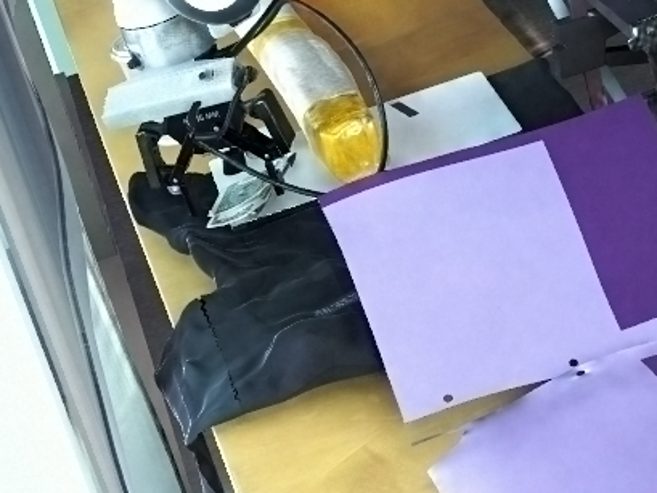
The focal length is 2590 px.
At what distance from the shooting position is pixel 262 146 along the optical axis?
2508 mm

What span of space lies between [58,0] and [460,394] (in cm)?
149.6

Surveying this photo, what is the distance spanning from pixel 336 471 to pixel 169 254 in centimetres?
54.5

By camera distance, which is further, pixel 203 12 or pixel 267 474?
pixel 203 12

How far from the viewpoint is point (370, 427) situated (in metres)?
2.124

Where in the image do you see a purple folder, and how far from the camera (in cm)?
(479,286), 213.9 cm

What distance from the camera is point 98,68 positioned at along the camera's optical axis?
3.136 meters

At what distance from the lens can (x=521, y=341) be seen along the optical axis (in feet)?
6.913

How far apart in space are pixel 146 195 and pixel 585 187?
1.931ft

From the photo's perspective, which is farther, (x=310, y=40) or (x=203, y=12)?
(x=310, y=40)

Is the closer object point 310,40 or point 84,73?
point 310,40

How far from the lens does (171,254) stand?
2.564m

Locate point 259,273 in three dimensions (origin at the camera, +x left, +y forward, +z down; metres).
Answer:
(0.063, 2.383, 0.025)

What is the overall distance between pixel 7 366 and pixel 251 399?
41.35 inches

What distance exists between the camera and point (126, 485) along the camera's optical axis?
1641 mm

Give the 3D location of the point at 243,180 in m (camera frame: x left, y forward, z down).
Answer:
(0.085, 2.588, -0.066)

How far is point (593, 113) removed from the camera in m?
2.220

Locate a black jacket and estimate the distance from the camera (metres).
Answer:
(297, 293), 2.330 metres

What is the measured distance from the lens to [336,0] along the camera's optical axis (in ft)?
10.190
